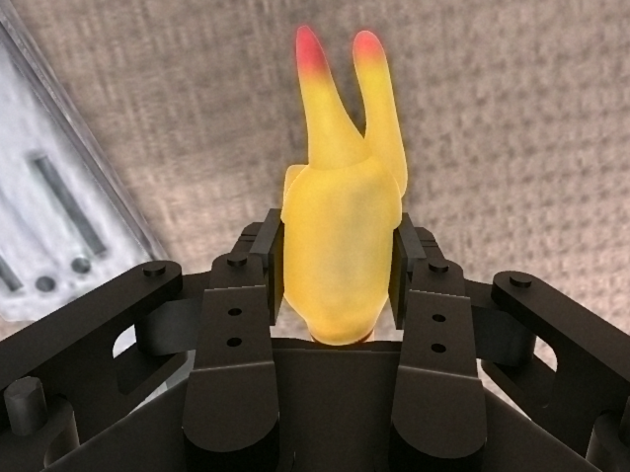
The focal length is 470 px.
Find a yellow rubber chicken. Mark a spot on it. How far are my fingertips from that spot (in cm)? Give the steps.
Where the fingertips would meet: at (337, 244), depth ≈ 15.5 cm
Yellow rubber chicken: at (339, 199), depth ≈ 13.4 cm
Forward = object depth - fingertip depth = 13.4 - 15.5 = -2.1 cm
Right of the fingertips ≈ 0.1 cm
Down from the fingertips ≈ -1.5 cm
Distance = √(forward² + right² + down²) = √((-2.1)² + 0.1² + (-1.5)²) = 2.6 cm
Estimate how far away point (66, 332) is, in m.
0.087
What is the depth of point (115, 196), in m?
0.172
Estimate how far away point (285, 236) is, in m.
0.141
